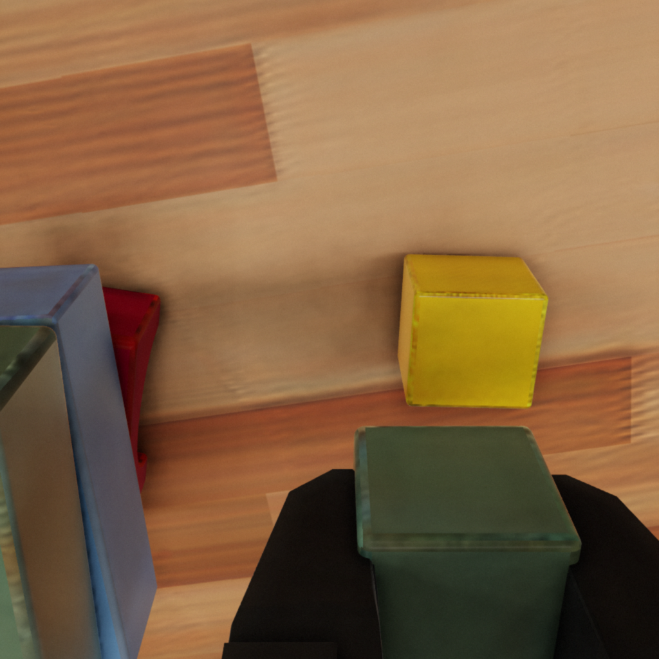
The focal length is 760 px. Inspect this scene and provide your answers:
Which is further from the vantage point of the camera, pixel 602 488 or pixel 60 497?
pixel 602 488

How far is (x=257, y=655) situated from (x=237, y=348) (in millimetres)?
127

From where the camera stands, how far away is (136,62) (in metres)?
0.170

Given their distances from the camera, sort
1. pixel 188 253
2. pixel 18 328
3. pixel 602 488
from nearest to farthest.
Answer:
pixel 18 328, pixel 188 253, pixel 602 488

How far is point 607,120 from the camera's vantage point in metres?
0.176

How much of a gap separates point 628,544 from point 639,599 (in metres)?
0.011

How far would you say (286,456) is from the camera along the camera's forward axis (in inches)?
8.47

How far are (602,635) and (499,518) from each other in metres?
0.019

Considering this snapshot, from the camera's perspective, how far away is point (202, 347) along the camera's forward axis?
0.201 m

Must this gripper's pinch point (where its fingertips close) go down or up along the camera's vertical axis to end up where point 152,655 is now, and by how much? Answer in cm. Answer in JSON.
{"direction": "down", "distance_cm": 7.4}

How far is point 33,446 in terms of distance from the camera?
12.2 centimetres

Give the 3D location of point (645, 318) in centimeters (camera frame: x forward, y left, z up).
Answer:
(19.8, -8.3, 0.3)

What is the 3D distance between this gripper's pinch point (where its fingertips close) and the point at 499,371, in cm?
6.2

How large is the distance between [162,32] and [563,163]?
0.097 metres

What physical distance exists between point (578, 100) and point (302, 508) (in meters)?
0.120

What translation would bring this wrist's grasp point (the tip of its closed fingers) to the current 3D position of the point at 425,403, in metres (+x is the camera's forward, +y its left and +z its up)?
(0.057, -0.004, 0.015)

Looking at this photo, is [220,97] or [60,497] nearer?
[60,497]

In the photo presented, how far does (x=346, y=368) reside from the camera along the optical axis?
203 millimetres

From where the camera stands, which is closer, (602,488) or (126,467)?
(126,467)

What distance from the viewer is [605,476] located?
0.218 metres

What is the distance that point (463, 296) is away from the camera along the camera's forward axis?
0.544 ft

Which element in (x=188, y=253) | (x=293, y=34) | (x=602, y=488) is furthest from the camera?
(x=602, y=488)

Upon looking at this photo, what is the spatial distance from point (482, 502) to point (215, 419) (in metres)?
0.120

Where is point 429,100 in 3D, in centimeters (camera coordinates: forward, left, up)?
(17.4, -2.3, 5.3)

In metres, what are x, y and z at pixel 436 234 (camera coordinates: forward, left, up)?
(0.188, -0.027, 0.024)

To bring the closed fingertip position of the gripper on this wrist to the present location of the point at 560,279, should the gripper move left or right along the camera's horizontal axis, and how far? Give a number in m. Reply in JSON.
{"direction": "right", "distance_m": 0.041}

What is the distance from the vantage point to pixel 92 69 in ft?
0.561
